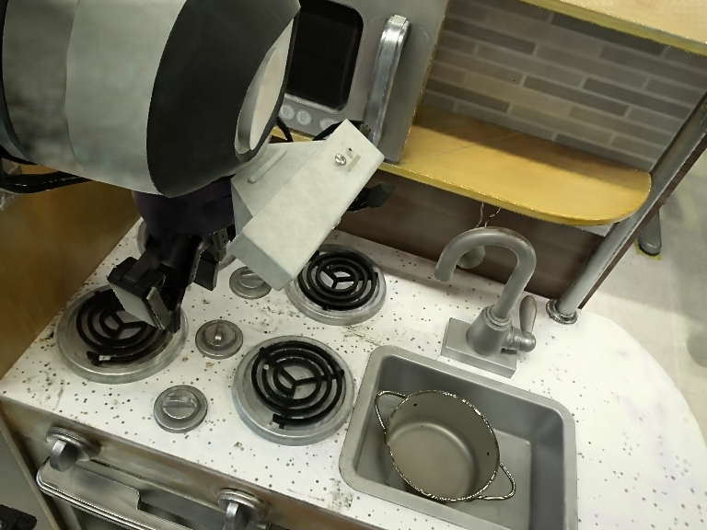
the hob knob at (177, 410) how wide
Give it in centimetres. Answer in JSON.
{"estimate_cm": 3.4}
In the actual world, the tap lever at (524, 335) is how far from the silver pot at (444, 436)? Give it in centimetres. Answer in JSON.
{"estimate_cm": 15.9}
